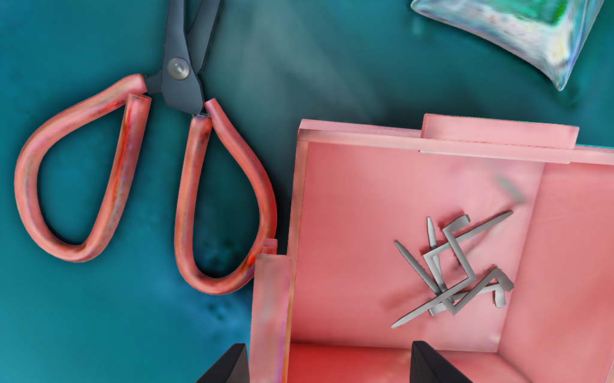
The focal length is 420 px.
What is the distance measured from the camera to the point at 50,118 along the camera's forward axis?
0.16m

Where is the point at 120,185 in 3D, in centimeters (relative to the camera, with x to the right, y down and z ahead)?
(-7.4, -0.2, 16.7)

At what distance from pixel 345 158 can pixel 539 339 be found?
11.5cm

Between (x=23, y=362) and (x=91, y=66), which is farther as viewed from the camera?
(x=23, y=362)

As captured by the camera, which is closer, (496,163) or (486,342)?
(496,163)

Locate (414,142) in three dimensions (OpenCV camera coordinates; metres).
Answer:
(0.028, -0.013, 0.108)

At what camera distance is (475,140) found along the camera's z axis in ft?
0.36

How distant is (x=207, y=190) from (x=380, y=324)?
100 mm

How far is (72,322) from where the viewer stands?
0.19 metres

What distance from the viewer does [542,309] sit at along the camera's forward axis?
0.18m

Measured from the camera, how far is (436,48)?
16.7cm

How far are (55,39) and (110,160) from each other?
0.162 ft

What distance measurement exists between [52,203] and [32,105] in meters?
0.04

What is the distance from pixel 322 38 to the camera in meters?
0.16

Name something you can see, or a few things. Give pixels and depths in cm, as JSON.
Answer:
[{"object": "red handled scissors", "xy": [180, 79], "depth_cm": 15.7}, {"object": "bent metal strip", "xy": [459, 222], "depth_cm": 17.6}]

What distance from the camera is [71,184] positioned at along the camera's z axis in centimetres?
17.5

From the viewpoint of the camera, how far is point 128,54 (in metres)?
0.16
